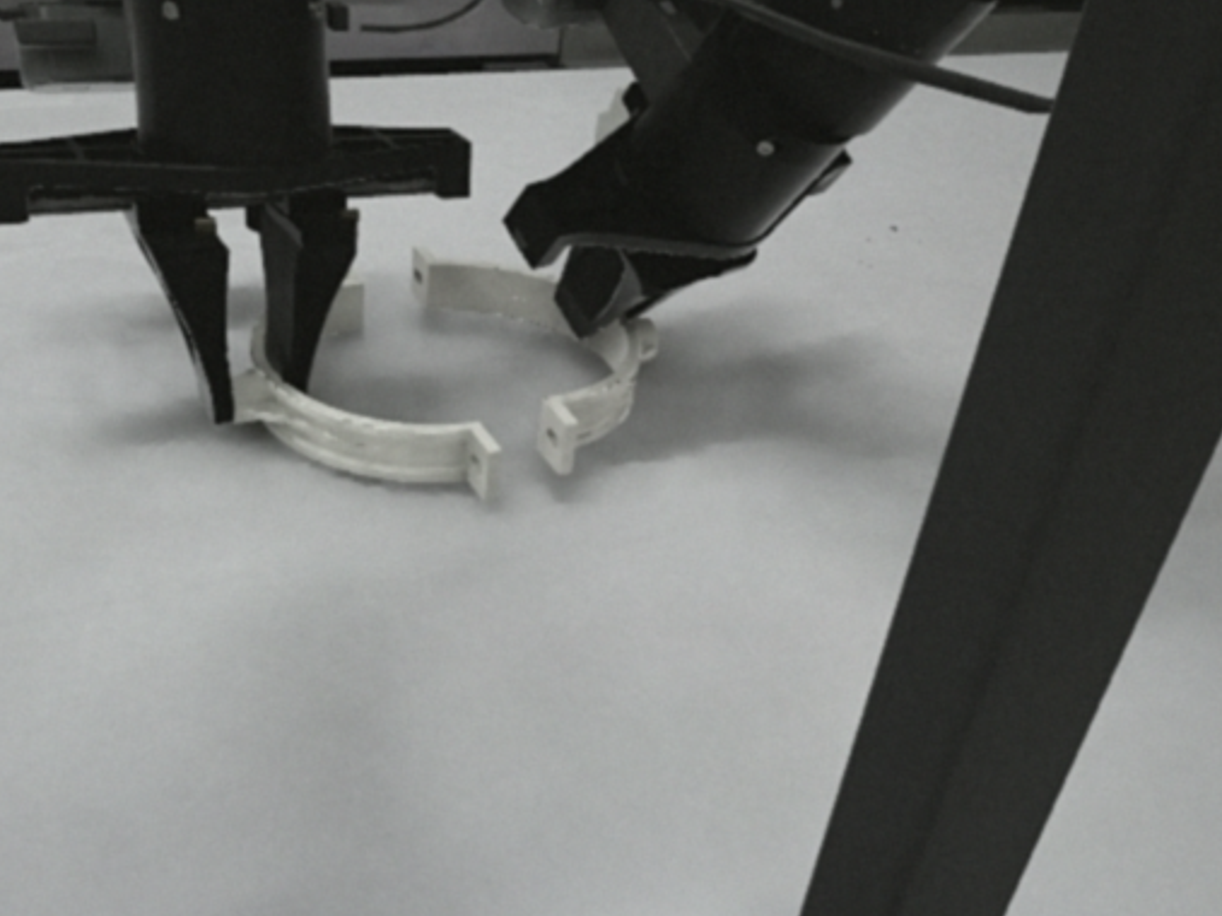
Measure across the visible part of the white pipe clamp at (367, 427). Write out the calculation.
Real size ≈ 10.0 cm
Endpoints: (249, 368), (496, 493)
Size in the image = √((496 - 249)² + (493 - 368)²) = 277 px
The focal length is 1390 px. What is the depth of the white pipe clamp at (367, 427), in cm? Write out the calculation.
Depth = focal length · real size / size in the image = 1390 · 10.0 / 277 = 50.2 cm
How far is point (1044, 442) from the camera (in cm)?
19.1
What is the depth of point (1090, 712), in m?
0.238
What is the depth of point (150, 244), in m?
0.421
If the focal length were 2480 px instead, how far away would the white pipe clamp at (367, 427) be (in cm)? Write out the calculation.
Depth = focal length · real size / size in the image = 2480 · 10.0 / 277 = 89.5 cm
